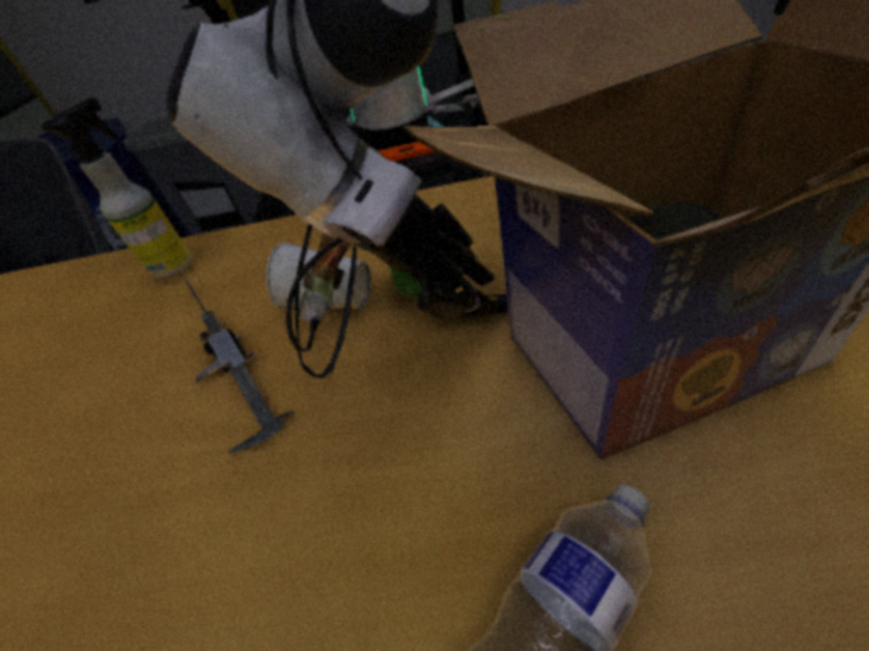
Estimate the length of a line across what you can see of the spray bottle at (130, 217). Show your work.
Actual size ~ 6.8 cm
Edges: (115, 230), (154, 200)
Size in the image = sqrt((154 - 115)**2 + (230 - 200)**2) = 49 px
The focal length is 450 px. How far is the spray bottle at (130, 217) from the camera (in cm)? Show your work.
Depth = focal length * actual size / size in the image = 450 * 6.8 / 49 = 62.4 cm
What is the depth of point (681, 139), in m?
0.395
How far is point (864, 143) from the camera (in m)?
0.321
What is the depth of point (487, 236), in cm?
64.4
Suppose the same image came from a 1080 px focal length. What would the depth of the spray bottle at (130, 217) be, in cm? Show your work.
Depth = focal length * actual size / size in the image = 1080 * 6.8 / 49 = 149.9 cm
